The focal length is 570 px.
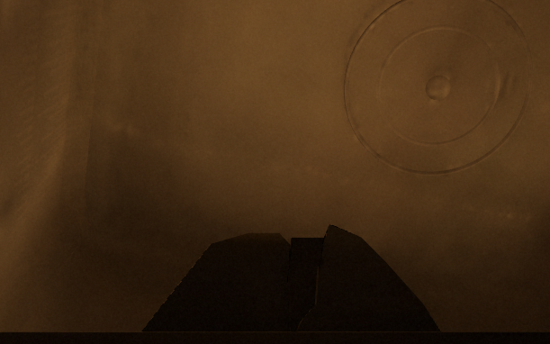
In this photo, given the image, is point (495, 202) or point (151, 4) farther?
point (495, 202)

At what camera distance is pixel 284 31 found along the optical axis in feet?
0.591

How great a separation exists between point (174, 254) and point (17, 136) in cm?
7.9

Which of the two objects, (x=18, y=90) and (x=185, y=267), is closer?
(x=18, y=90)

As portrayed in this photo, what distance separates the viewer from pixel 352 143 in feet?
0.632

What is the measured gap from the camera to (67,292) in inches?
6.73

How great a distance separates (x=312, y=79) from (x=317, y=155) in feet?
0.085

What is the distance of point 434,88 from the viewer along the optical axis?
0.606 feet

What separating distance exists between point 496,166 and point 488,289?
48 mm

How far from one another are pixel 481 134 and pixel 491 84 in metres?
0.017

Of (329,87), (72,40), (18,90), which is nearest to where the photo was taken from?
(18,90)

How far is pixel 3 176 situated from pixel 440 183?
0.446 ft

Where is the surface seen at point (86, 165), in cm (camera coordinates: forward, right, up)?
(19.1, -6.2, 0.2)

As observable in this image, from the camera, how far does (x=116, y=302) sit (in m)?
0.179

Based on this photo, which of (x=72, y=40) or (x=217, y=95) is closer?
(x=72, y=40)

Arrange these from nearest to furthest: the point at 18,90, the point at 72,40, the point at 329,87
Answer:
the point at 18,90 < the point at 72,40 < the point at 329,87

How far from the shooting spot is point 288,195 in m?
0.199

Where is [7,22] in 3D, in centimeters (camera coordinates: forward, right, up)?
(12.1, -5.6, 3.1)

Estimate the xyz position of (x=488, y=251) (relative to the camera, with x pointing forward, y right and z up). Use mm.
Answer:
(206, 77, -29)

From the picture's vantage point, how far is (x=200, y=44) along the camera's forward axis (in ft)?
0.596

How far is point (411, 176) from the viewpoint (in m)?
0.197

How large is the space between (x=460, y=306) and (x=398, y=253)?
3.1 centimetres

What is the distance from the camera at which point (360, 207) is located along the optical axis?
7.90 inches
